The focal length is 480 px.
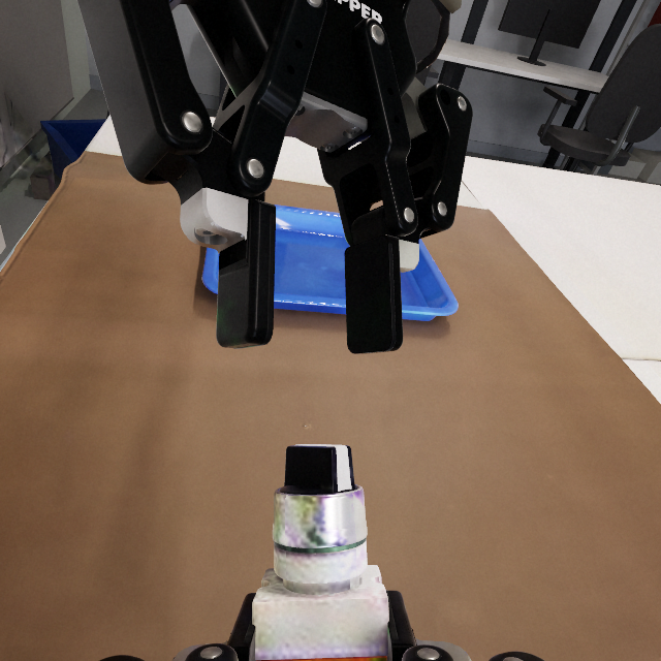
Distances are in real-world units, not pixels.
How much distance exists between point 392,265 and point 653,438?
564 millimetres

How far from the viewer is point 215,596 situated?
0.351 metres

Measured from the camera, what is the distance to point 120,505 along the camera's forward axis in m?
0.386

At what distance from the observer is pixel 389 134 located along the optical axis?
15.2 centimetres

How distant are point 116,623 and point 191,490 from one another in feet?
0.350

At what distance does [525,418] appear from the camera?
0.549 meters

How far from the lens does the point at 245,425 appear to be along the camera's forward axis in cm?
46.5

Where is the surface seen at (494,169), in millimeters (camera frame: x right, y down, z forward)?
(433, -425, 1276)

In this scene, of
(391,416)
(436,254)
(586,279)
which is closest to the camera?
(391,416)

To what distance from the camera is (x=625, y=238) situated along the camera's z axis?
1085 millimetres

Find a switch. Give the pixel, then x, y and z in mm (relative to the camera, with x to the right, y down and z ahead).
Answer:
(341, 623), at (3, 78, 128)

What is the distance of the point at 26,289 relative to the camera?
0.542 m

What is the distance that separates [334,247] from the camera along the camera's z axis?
764 mm

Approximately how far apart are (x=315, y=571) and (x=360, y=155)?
0.129 metres

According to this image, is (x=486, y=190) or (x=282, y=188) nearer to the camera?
(x=282, y=188)

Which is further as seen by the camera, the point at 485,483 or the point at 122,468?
the point at 485,483

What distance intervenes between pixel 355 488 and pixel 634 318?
81.8 cm

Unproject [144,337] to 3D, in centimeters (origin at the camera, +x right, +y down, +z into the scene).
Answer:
(-20.1, 0.7, 52.0)
